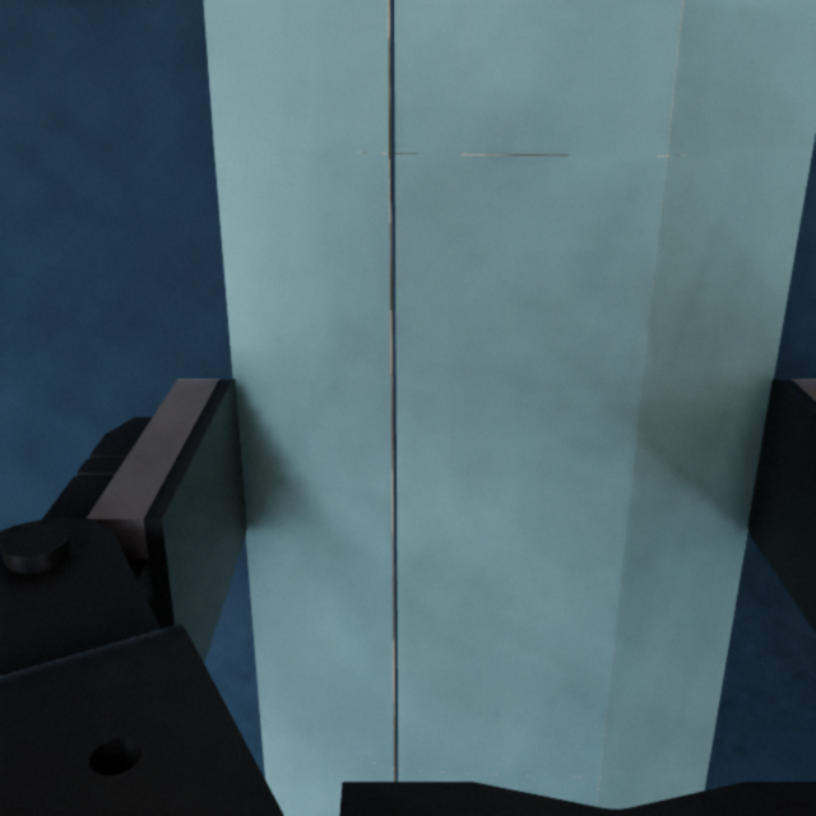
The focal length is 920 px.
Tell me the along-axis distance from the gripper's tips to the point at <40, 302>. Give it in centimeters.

8.7cm.

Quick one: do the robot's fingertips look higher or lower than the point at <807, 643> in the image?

Higher.

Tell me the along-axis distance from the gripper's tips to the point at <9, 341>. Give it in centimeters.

8.7cm.

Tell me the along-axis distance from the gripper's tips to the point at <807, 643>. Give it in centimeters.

8.5cm.

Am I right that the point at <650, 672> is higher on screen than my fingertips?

No.

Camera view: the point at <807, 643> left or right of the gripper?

Right.

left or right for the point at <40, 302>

Left.

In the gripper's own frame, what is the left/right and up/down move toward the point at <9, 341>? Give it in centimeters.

10.0cm to the left; 1.5cm down.

